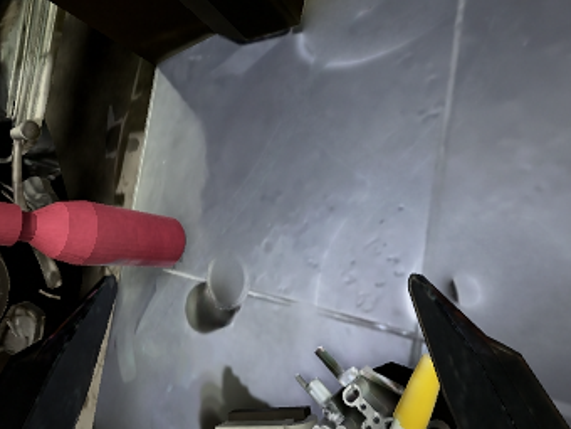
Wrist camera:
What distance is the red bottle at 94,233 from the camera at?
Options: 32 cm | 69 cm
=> 32 cm
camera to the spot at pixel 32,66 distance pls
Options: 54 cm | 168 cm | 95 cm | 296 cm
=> 54 cm
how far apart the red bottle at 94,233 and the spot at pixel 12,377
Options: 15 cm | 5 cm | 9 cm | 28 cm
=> 28 cm
